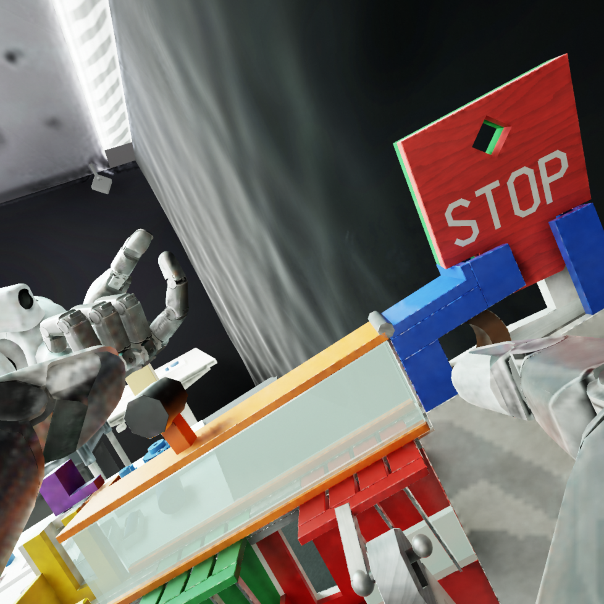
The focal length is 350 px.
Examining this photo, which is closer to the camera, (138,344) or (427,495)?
(427,495)

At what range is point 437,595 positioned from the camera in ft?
0.415

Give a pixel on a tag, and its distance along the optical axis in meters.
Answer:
(444, 175), 0.136 meters

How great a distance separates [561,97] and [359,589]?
0.191 meters

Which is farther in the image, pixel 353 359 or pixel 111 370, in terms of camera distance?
pixel 353 359

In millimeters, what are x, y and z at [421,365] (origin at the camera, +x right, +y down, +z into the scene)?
(51, 28, 150)

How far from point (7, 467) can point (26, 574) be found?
0.609 meters

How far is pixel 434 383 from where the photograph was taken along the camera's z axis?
0.494ft

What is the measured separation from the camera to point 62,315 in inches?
11.19

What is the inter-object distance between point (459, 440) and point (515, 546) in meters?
0.059

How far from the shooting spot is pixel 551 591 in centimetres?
2.1

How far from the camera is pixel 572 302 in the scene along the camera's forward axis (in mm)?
165

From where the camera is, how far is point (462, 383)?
0.082 m

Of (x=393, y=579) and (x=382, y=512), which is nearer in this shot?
(x=393, y=579)

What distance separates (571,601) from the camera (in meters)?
0.019

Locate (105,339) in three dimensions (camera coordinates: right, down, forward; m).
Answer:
(-0.171, 0.034, 0.305)

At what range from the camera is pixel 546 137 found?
13.4cm

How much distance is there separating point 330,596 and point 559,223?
0.730 ft
